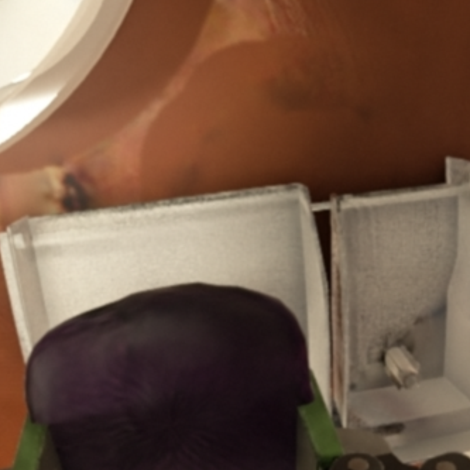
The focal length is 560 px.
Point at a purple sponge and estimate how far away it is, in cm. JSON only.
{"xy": [157, 424], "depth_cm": 14.2}
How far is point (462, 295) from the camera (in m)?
0.196
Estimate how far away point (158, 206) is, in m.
0.202
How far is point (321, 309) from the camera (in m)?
0.188
